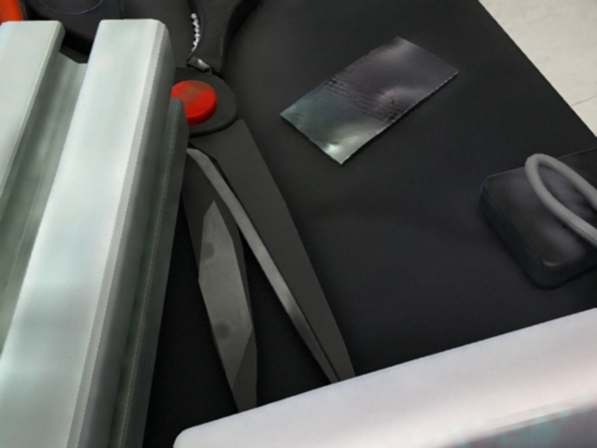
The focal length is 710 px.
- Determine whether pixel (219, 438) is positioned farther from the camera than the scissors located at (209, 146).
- No
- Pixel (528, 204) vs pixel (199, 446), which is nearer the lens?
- That would be pixel (199, 446).
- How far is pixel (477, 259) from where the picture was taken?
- 17.7 centimeters or so.
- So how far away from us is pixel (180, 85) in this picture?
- Somewhere near 20.2 centimeters.
